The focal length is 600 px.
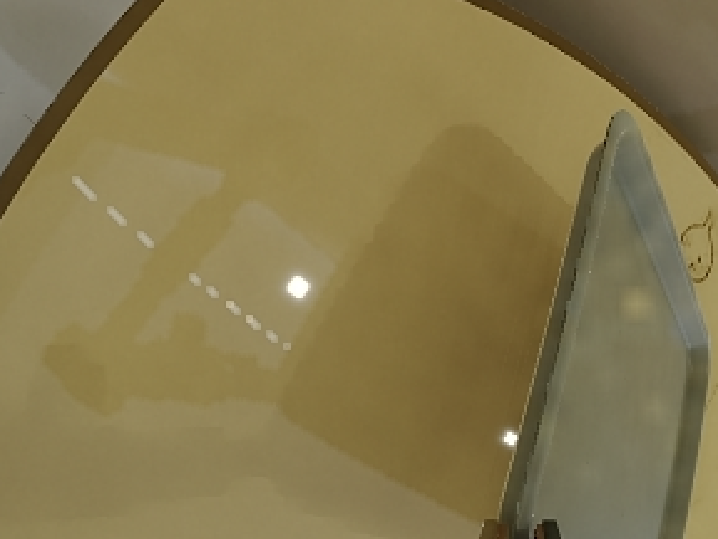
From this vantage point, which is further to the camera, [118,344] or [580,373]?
[118,344]

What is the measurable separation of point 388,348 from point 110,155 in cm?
18.0

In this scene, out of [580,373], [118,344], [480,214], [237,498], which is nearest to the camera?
[580,373]

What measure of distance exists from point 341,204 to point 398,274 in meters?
0.050

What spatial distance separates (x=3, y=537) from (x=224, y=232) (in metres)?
0.198

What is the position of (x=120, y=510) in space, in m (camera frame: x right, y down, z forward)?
(-0.128, 0.118, 0.275)

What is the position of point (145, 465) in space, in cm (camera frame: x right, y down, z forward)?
(-11.2, 9.6, 28.1)

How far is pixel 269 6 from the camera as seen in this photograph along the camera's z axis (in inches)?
11.87

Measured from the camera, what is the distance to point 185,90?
0.287 metres

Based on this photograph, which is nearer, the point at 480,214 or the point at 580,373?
the point at 580,373

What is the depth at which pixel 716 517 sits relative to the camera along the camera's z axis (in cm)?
45.0

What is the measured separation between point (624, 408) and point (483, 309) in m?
0.103

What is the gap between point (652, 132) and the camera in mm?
408

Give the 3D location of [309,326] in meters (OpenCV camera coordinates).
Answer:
(-0.027, 0.030, 0.313)

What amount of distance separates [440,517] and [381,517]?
0.041m

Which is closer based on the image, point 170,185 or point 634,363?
point 170,185

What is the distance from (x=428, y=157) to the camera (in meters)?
0.338

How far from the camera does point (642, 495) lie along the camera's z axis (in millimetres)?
332

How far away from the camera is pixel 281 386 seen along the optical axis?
1.010 ft

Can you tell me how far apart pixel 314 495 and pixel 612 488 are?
0.164m

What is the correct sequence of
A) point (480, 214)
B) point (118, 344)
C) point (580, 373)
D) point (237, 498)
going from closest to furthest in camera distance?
1. point (580, 373)
2. point (118, 344)
3. point (237, 498)
4. point (480, 214)

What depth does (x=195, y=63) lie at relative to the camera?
0.947ft

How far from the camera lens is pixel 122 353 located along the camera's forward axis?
0.913ft
